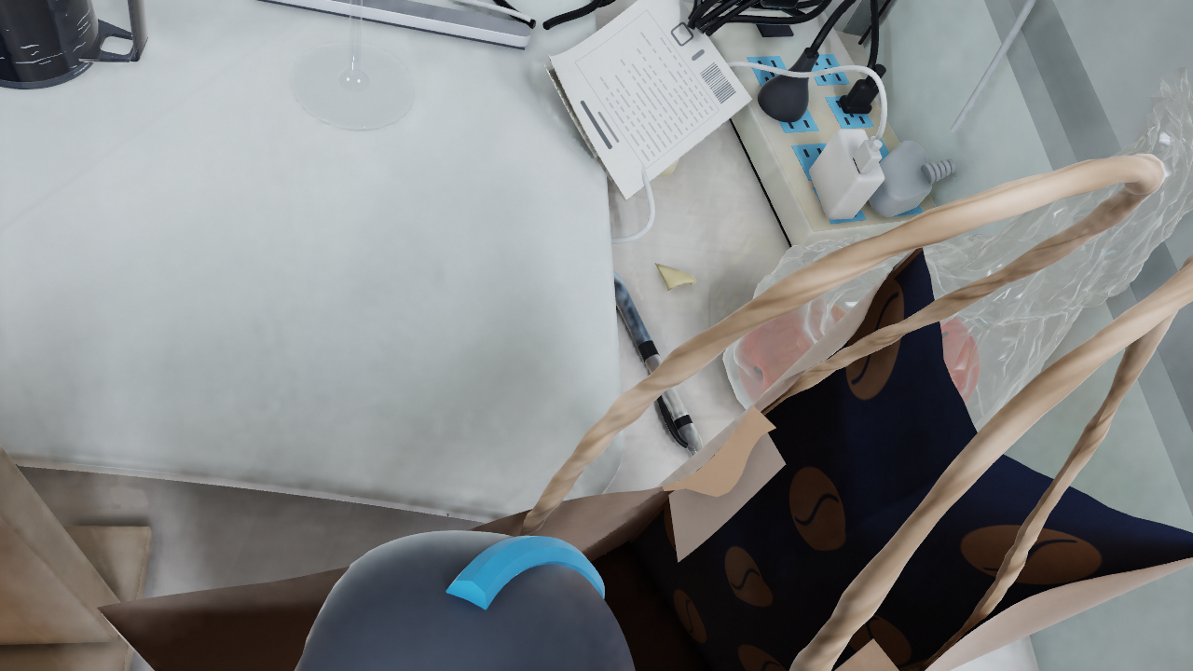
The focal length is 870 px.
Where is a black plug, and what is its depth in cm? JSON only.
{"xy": [774, 98], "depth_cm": 62.5}
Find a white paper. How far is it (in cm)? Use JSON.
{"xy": [652, 109], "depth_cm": 57.0}
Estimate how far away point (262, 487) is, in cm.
39.4
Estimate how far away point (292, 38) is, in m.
0.519
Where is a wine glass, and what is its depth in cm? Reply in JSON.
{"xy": [342, 87], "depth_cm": 50.4}
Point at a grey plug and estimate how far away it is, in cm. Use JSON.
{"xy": [910, 178], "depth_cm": 60.6}
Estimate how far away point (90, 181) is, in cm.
43.8
